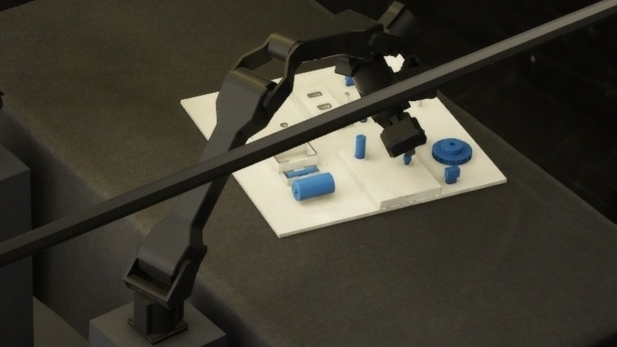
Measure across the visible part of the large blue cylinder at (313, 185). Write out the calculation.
True size ≈ 6.6 cm
Opposite edges: (291, 191), (334, 181)
Size in pixels = √((334 − 291)² + (191 − 181)²) = 44 px
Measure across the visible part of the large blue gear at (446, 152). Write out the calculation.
True size ≈ 6.3 cm
Opposite edges: (431, 152), (472, 152)
Size in pixels = 472 − 431 = 41 px
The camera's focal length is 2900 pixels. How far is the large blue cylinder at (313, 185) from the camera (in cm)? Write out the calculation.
Distance = focal length × true size ÷ size in pixels = 2900 × 6.6 ÷ 44 = 435.0 cm
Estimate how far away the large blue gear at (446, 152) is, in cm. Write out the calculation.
Distance = focal length × true size ÷ size in pixels = 2900 × 6.3 ÷ 41 = 445.6 cm
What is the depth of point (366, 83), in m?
4.331
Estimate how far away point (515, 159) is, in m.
4.528
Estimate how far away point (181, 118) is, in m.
4.574
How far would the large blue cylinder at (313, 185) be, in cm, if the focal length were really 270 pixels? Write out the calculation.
Distance = focal length × true size ÷ size in pixels = 270 × 6.6 ÷ 44 = 40.5 cm
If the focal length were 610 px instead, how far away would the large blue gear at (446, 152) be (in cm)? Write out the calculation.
Distance = focal length × true size ÷ size in pixels = 610 × 6.3 ÷ 41 = 93.7 cm
